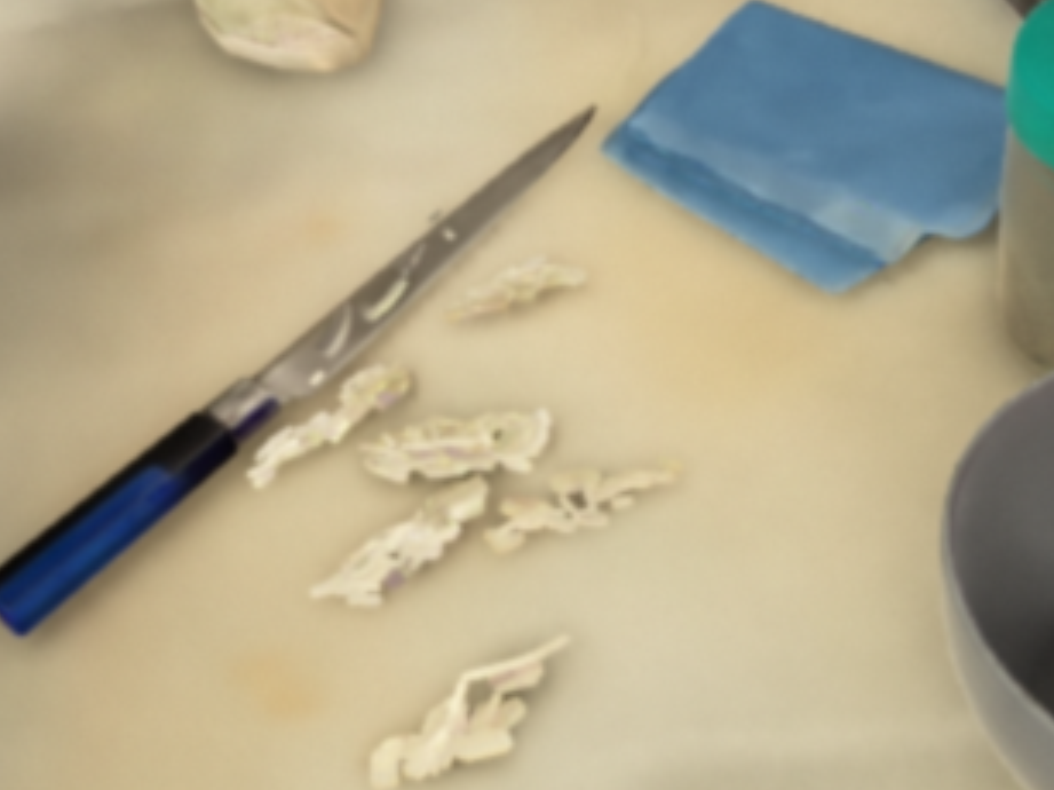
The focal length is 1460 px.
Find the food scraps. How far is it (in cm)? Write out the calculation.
Position in the image: (465, 736)
Edge pixels: (460, 682), (488, 755)
Size in pixels = √((488 - 460)² + (755 - 682)²) = 78 px
True size ≈ 2.4 cm
Depth = focal length · true size / size in pixels = 1460 · 2.4 / 78 = 44.9 cm
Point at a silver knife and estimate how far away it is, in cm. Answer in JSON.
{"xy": [248, 400], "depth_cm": 55.1}
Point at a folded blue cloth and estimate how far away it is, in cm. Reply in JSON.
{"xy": [846, 163], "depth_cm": 57.0}
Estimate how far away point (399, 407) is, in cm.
55.0
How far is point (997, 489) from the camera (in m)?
0.401
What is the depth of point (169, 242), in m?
0.645
